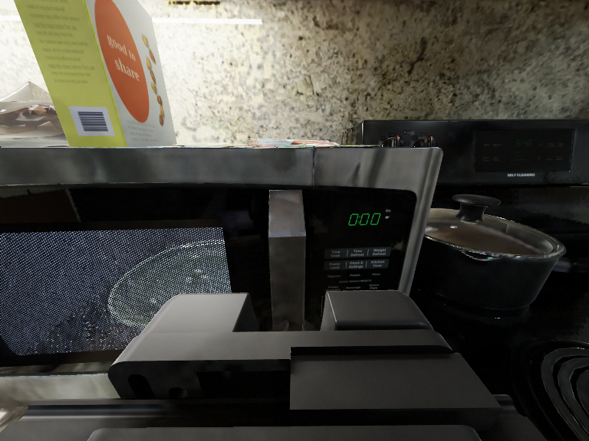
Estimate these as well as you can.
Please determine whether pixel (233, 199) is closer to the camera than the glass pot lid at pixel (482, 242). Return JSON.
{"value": true}
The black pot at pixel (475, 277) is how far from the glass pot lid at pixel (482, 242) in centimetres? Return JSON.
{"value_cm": 4.9}
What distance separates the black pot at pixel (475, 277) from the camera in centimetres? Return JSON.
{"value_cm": 26.4}
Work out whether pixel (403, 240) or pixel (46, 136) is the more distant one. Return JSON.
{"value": "pixel (46, 136)"}
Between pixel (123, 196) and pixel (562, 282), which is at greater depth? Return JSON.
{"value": "pixel (562, 282)"}
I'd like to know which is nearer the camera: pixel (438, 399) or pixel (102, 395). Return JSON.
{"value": "pixel (438, 399)"}
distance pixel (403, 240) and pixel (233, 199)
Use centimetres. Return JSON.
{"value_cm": 14.7}
